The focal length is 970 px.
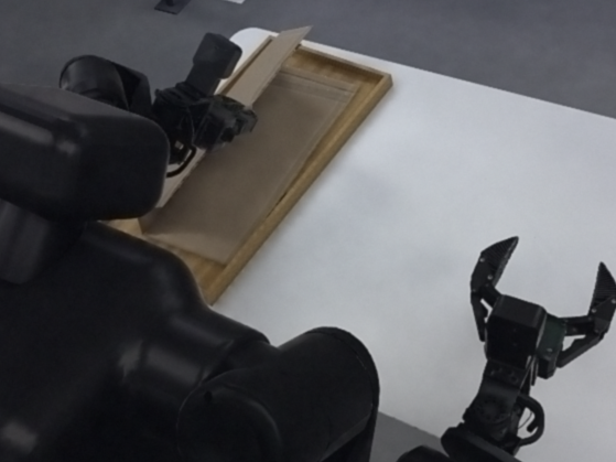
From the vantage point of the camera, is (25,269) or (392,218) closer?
(25,269)

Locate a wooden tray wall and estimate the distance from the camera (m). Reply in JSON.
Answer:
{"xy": [339, 137], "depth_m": 1.550}

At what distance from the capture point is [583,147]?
1.461 m

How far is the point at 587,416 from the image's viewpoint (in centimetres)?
119.6

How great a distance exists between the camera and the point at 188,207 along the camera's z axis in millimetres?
1536

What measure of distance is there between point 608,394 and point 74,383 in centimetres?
77.1

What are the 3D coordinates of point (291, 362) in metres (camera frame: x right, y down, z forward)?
(-0.011, 0.090, 0.670)

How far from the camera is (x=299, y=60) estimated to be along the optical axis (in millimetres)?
1708

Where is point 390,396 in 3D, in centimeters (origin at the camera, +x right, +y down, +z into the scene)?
(10.8, 21.6, 127.2)

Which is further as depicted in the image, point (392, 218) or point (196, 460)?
point (392, 218)

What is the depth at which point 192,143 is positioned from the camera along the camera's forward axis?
1296 mm

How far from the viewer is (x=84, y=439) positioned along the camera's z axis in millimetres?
665

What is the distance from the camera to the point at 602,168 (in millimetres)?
1429

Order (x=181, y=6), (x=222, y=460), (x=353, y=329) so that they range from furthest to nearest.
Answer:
(x=181, y=6), (x=353, y=329), (x=222, y=460)

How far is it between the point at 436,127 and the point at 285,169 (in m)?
0.251

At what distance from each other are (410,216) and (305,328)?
237 millimetres

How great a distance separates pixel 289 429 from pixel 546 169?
0.931 metres

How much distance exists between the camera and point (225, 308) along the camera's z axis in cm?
141.7
